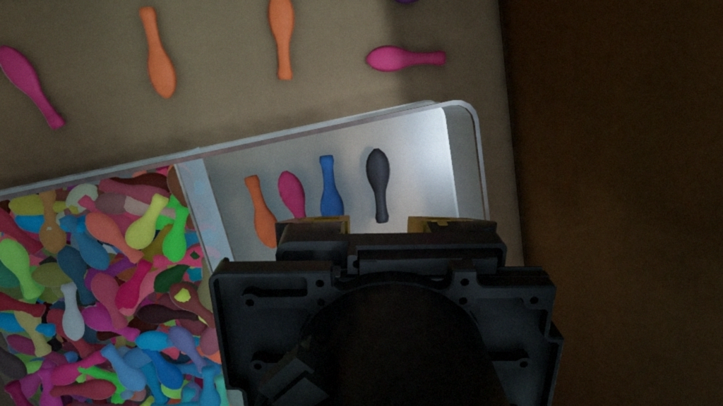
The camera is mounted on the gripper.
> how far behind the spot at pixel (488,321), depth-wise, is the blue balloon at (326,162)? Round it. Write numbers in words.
five inches
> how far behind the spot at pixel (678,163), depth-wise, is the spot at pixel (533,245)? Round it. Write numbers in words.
five inches
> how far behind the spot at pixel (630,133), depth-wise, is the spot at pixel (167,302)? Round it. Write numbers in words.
three inches
